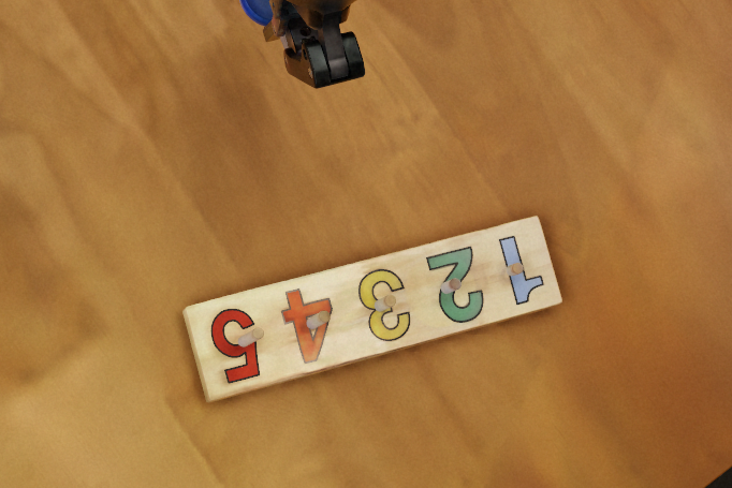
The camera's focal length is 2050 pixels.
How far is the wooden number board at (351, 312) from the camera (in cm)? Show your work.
Actual size: about 21.7 cm
Edges: (194, 355), (550, 258)
Size in pixels = sqrt((550 - 194)^2 + (355 - 258)^2) = 369 px
Distance from the camera = focal length * actual size / size in pixels = 2050 * 21.7 / 369 = 120.6 cm
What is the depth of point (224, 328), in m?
1.150
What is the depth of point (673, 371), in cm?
122.0
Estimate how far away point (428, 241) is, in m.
1.199
